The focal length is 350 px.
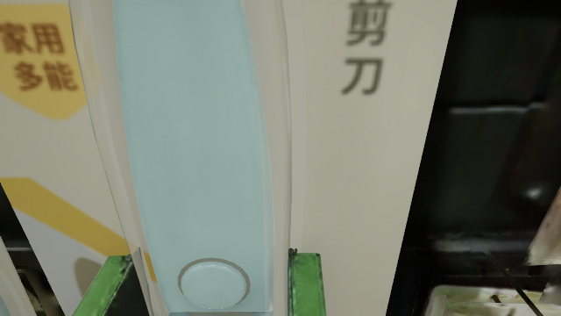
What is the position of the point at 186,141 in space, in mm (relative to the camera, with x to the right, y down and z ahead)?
(-18, -3, 66)

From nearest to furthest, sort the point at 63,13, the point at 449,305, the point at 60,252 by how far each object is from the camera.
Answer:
the point at 63,13
the point at 60,252
the point at 449,305

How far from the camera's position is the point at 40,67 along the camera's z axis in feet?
0.216

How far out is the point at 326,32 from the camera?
63 mm

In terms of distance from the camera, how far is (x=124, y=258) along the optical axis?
82 mm

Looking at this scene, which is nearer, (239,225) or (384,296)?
(239,225)

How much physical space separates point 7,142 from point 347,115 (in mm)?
72

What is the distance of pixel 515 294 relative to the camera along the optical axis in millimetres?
391

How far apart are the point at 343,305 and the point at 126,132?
7.5cm

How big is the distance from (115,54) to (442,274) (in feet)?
1.487

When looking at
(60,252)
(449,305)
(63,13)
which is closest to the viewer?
(63,13)

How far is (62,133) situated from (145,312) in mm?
48

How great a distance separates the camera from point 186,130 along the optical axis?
0.212 ft

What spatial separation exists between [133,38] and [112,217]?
4.7cm

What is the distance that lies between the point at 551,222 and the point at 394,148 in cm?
13.9

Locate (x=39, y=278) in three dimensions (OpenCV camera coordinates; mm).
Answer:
(-319, 159, 458)

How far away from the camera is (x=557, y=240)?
0.546 ft

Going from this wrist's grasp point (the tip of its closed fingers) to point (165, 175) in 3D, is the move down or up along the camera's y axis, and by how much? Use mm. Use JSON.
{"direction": "up", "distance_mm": 29}

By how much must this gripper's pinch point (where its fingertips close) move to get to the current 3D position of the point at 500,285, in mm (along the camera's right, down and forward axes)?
(262, 110, 295)

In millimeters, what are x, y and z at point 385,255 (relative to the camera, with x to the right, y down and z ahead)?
(27, 26, 91)

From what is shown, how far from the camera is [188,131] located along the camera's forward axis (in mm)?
65

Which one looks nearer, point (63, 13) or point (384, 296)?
point (63, 13)

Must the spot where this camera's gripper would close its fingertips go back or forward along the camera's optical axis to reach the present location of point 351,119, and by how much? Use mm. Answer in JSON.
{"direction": "back", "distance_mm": 20}

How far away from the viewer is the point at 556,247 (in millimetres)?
169

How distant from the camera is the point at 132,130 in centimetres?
6.5

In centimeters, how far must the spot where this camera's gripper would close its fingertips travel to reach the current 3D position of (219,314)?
1.2
